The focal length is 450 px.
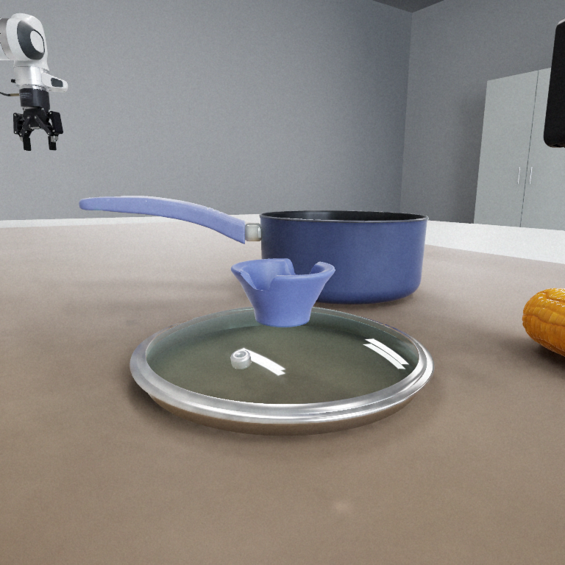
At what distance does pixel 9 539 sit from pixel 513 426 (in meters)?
0.201

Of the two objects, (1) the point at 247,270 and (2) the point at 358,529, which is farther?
(1) the point at 247,270

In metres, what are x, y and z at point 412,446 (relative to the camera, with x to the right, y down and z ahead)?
(0.055, 0.069, 0.189)

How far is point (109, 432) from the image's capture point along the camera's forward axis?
0.197 meters

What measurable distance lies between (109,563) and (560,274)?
1.988 feet

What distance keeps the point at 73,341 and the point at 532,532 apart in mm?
284

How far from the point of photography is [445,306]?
16.28 inches

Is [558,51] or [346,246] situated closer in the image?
[558,51]

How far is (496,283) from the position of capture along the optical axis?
0.515 metres

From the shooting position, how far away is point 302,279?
0.233m

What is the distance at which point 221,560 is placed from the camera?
13.0cm

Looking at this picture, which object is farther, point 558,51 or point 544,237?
point 544,237

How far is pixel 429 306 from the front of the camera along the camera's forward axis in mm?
413

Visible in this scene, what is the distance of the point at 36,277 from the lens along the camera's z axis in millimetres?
527

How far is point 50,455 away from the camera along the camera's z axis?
18.0 centimetres

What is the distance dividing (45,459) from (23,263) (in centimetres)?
52.4

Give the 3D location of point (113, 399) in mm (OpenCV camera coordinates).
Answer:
(-86, 59, 228)
